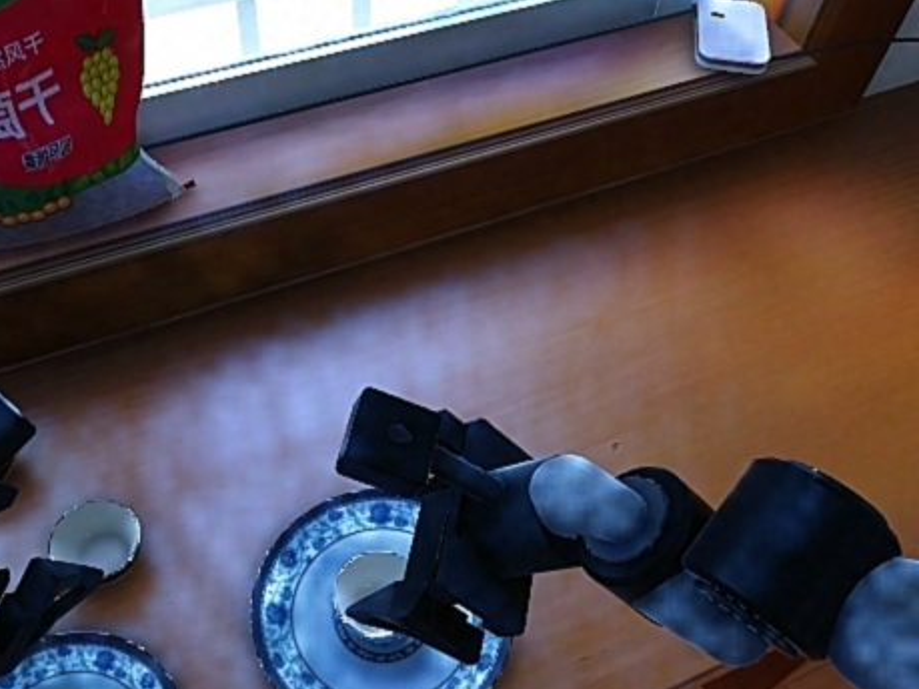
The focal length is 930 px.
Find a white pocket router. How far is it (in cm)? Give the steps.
Pixel: (717, 47)
Edges: (694, 31), (768, 40)
Size in the image = √((768 − 694)² + (40 − 31)²) = 75 px
Actual size ≈ 6.8 cm
Distance = focal length × actual size ÷ size in the image = 930 × 6.8 ÷ 75 = 84.3 cm
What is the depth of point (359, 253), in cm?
82.1
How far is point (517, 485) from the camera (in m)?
0.461
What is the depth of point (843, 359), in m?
0.791
